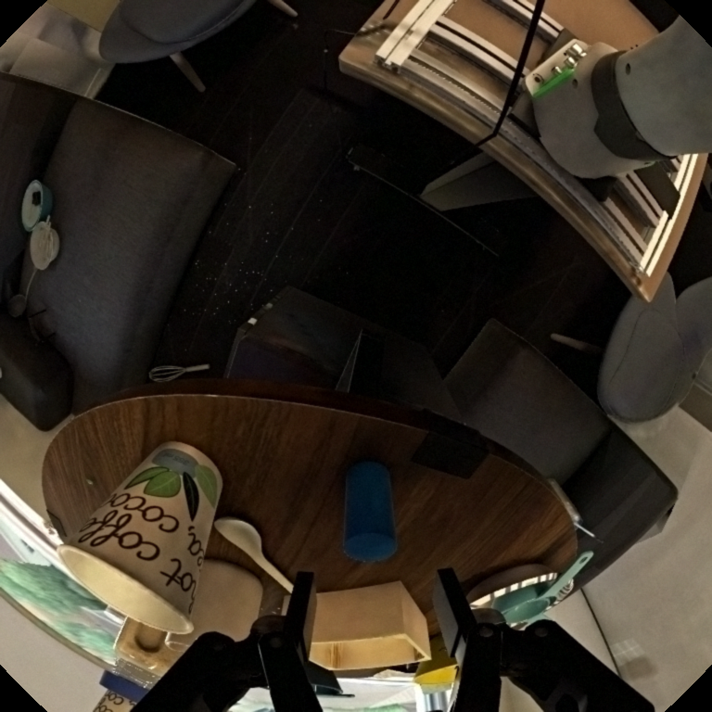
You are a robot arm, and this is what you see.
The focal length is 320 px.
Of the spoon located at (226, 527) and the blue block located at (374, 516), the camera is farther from the spoon.
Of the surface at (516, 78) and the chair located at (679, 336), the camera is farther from the chair located at (679, 336).
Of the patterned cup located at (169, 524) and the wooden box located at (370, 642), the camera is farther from the wooden box.
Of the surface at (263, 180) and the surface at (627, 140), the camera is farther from the surface at (263, 180).
